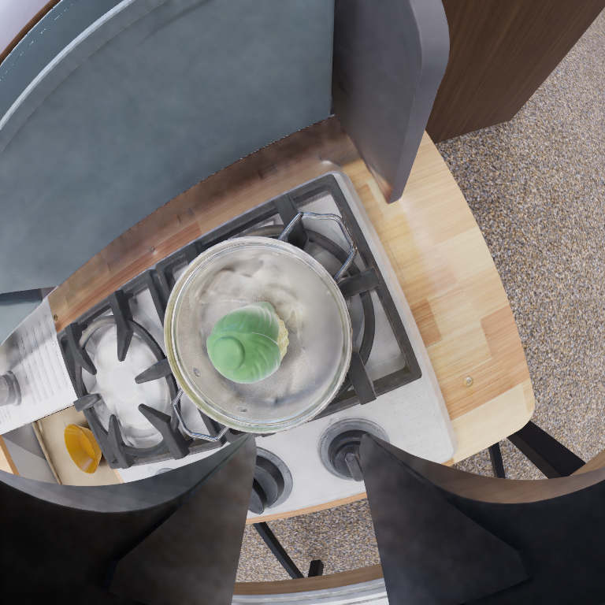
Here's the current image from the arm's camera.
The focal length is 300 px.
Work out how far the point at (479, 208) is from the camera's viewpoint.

About 66.2 centimetres

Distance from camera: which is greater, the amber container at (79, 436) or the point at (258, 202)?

The amber container at (79, 436)

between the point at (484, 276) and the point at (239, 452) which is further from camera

The point at (484, 276)

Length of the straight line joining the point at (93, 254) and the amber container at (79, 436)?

About 36.9 centimetres

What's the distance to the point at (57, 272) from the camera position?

About 16.2 centimetres

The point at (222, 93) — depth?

About 9.6 centimetres

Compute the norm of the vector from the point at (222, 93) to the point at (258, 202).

About 11.0 centimetres

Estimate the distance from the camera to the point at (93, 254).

About 17.1 centimetres

